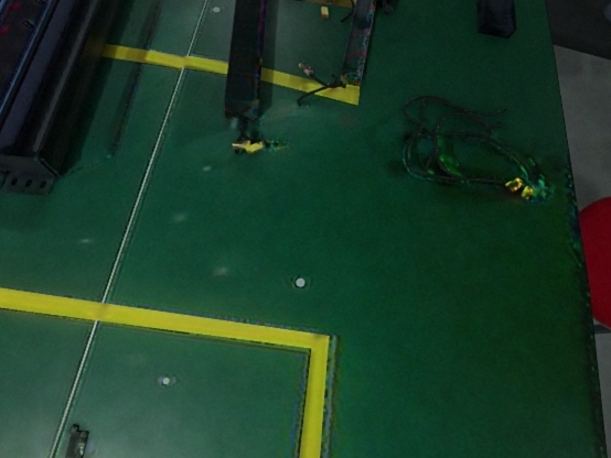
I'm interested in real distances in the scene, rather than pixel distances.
distance between pixel column 7, row 322 and pixel column 399, row 96: 0.60 meters
closest to lens, pixel column 7, row 322 or pixel column 98, row 22: Pixel column 7, row 322
range to pixel column 340, row 412: 0.43 meters
pixel column 84, row 410 depth: 0.40 meters
dist pixel column 84, row 410 to pixel column 373, row 311: 0.34 meters
